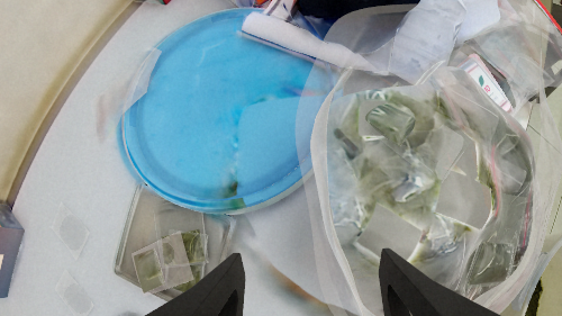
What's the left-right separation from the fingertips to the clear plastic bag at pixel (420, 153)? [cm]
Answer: 9.0 cm to the right.
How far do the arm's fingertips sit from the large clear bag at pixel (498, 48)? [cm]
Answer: 27.9 cm.
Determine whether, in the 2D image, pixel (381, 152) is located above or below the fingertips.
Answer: Above.
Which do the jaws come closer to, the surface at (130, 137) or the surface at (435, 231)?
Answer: The surface at (435, 231).
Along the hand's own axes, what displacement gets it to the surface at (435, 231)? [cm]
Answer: 9.8 cm to the right / 4.9 cm down / 8.4 cm forward.
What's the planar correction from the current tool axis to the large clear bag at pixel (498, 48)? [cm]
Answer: 19.1 cm to the right / 9.4 cm up.
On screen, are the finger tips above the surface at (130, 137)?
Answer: No.
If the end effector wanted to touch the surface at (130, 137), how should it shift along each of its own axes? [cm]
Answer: 25.4 cm to the left / 3.1 cm down / 27.6 cm forward.
